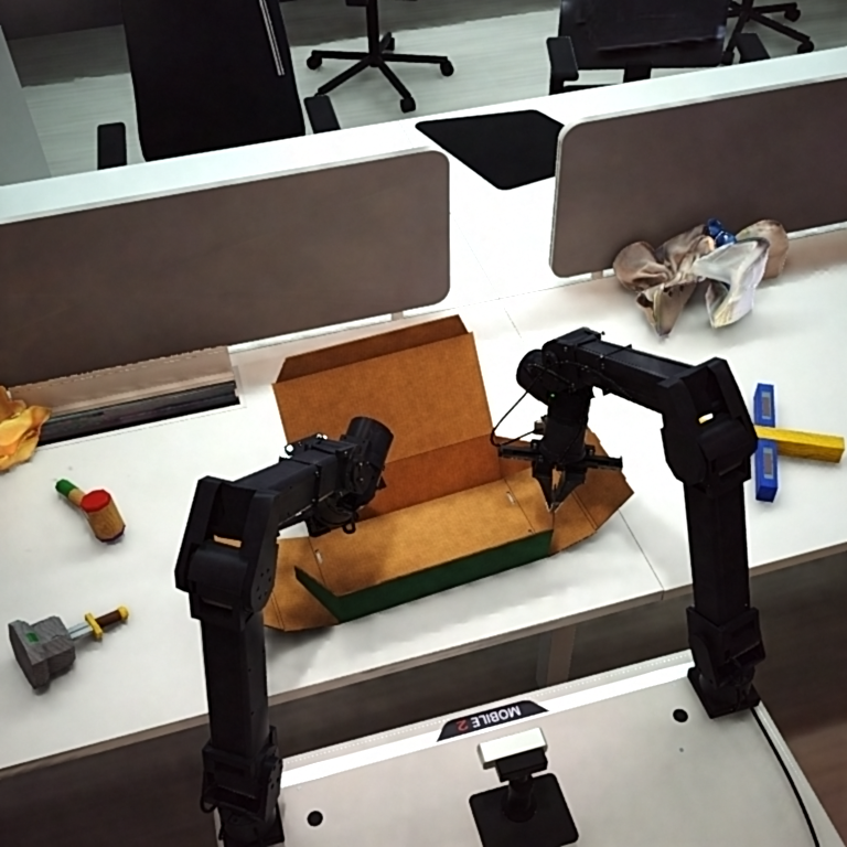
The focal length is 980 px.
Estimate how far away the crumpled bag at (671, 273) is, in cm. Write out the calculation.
Physical size ≈ 16.4 cm
Endpoints: (636, 298), (713, 244)
Size in pixels = √((713 − 636)² + (298 − 244)²) = 94 px
Distance = focal length × physical size / size in pixels = 980 × 16.4 / 94 = 171.0 cm
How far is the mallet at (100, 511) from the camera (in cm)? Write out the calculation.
Physical size ≈ 8.0 cm
Endpoints: (90, 491), (115, 540)
Size in pixels = √((115 − 90)² + (540 − 491)²) = 55 px
Distance = focal length × physical size / size in pixels = 980 × 8.0 / 55 = 142.5 cm
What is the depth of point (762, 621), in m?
2.198
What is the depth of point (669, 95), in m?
2.390
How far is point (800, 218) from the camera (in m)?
1.918
